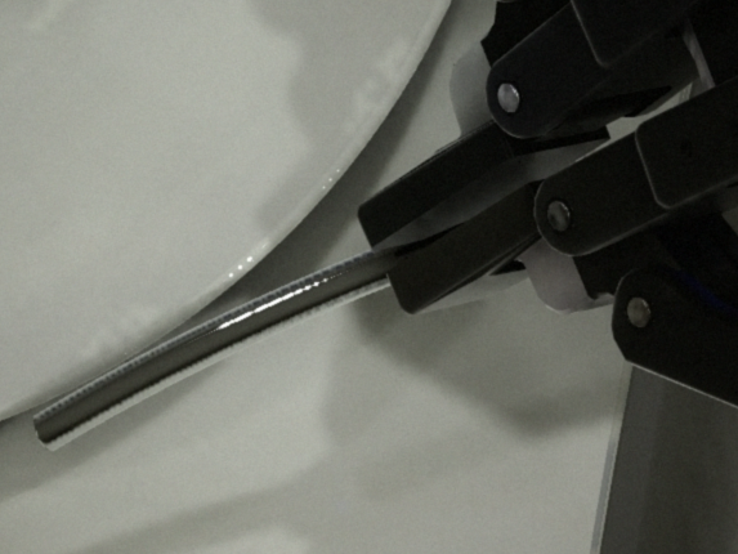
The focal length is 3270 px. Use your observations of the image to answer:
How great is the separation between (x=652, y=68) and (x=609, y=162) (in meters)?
0.015

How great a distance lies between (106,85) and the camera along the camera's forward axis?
1.848 ft

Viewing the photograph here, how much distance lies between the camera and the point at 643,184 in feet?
1.446

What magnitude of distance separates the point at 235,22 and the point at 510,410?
82mm

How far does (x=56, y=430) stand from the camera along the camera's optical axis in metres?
0.508

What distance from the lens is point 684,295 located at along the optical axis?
1.444ft

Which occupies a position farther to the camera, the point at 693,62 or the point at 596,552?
the point at 596,552

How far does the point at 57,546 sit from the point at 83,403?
0.056 metres

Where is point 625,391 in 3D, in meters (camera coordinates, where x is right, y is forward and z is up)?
(0.044, 0.561, -0.020)

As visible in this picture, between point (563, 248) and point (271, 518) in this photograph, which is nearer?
point (563, 248)

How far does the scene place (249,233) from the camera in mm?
541

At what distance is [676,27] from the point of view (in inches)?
17.31

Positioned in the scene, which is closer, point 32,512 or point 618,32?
point 618,32

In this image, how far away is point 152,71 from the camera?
562mm

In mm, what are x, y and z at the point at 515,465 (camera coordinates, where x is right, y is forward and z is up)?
(25, 558, -32)

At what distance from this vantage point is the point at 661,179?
43.3 centimetres
